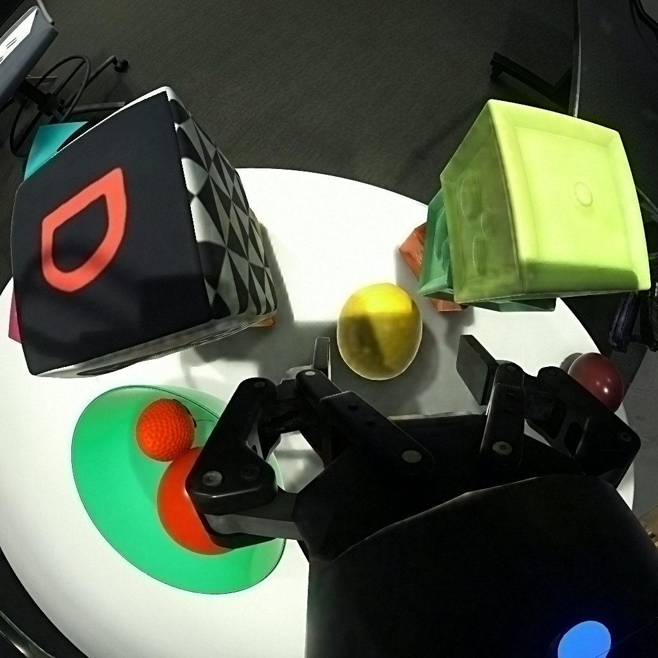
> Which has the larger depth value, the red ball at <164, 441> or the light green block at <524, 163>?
The red ball.
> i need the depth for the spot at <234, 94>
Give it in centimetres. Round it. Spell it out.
Ninety-five centimetres.
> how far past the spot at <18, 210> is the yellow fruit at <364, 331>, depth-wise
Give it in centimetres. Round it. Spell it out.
Ten centimetres.
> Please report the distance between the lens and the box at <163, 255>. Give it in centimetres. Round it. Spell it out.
Seven centimetres.
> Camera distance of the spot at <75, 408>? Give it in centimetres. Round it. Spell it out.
Twenty-four centimetres.
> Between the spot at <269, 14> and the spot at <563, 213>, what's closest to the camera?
The spot at <563, 213>.
